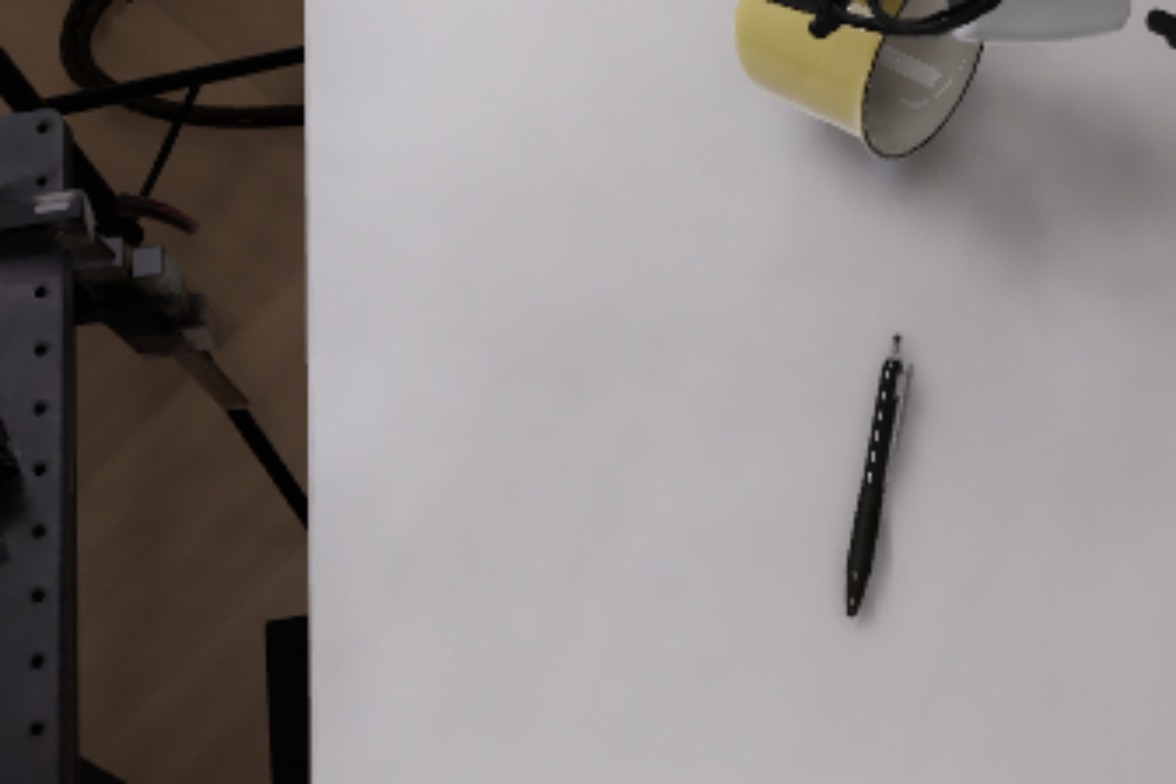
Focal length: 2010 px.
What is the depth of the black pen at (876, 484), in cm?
97.2
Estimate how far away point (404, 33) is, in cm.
103.9
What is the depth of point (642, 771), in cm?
88.4
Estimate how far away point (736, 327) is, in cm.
96.1
